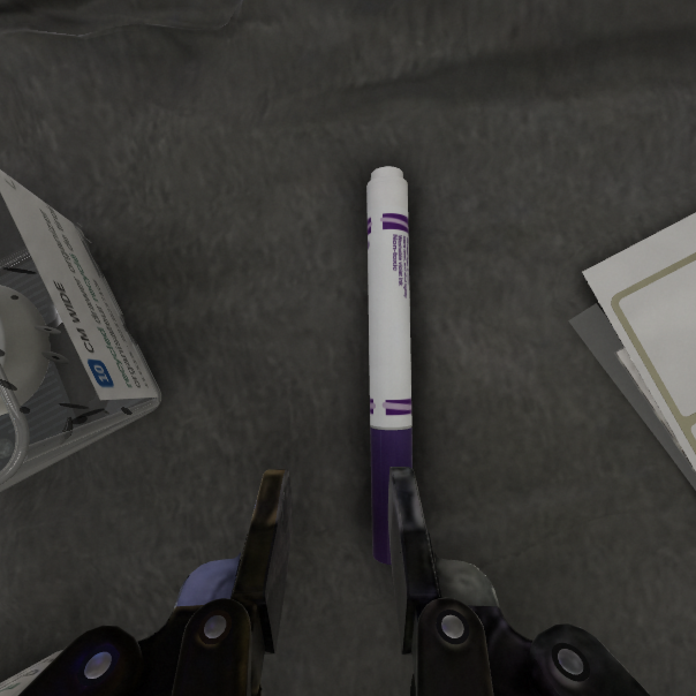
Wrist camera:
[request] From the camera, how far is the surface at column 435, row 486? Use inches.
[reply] 5.9
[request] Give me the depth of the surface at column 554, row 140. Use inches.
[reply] 6.0
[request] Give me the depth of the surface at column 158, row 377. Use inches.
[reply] 6.2
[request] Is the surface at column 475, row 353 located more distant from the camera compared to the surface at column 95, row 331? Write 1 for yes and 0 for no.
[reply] 1
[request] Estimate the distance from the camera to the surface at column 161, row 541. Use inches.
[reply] 6.0
